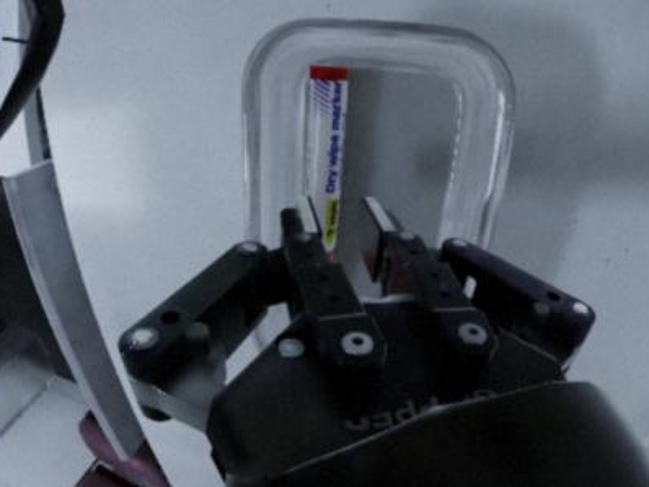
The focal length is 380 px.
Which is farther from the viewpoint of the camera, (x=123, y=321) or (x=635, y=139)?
(x=123, y=321)

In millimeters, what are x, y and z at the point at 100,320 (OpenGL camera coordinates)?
(-205, -76, -307)

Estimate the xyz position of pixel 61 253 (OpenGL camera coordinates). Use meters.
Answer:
(-0.361, -0.021, -0.439)

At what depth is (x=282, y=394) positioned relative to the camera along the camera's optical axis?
0.070m

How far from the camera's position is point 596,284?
0.208 m

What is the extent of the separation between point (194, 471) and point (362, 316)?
1.539 feet

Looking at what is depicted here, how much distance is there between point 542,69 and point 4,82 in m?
0.613

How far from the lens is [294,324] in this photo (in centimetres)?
9.0

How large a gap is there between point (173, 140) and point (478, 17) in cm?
18.6

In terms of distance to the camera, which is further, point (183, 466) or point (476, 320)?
point (183, 466)

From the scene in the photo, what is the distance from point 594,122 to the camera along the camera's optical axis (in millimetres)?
166

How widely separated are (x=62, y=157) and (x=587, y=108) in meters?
0.347

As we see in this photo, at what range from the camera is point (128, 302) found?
0.286 m

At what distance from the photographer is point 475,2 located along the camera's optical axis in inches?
5.98

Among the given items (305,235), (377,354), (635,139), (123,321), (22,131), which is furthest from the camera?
(22,131)

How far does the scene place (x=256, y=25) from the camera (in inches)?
6.85

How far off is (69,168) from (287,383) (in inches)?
10.18

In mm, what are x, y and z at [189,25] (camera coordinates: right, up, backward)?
(-72, 121, -178)

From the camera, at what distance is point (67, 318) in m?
0.458

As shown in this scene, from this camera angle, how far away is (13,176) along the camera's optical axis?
343mm

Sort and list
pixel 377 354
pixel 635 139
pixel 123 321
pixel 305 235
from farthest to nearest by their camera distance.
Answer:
pixel 123 321 > pixel 635 139 > pixel 305 235 > pixel 377 354

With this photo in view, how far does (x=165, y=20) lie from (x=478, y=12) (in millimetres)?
171

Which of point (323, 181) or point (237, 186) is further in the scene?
point (237, 186)
